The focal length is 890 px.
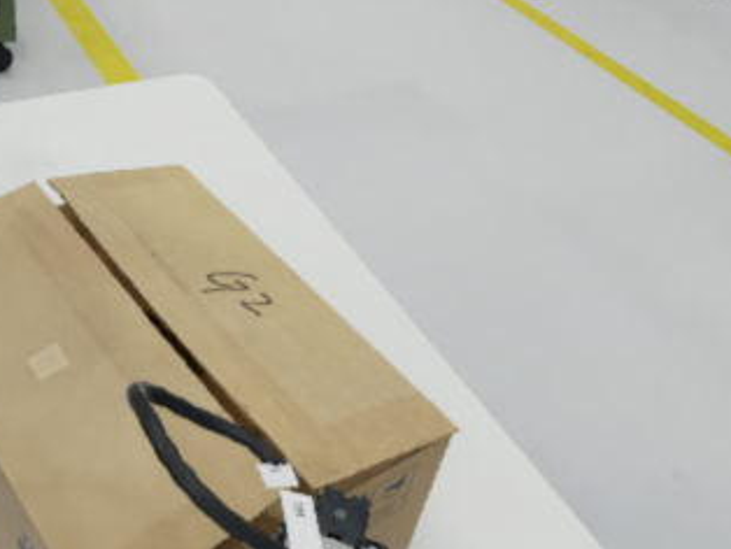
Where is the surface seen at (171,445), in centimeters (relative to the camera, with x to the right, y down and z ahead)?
(-5.9, 5.2, 26.6)

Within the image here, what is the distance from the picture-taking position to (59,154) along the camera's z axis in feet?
3.080

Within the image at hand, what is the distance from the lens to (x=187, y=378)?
0.503 meters

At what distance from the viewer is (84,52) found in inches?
93.10

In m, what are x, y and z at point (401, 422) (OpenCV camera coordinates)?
(0.019, 0.086, 0.532)

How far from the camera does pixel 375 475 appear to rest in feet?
1.683

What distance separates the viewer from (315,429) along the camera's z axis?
1.642 feet

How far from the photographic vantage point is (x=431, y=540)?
0.680 metres

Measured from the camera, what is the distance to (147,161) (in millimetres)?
958

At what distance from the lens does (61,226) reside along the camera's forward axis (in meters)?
0.575

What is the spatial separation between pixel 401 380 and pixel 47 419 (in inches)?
8.52

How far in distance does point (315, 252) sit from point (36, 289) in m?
0.391

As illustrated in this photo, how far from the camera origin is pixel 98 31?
97.33 inches

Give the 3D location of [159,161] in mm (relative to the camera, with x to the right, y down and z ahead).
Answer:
(-228, -125, 962)
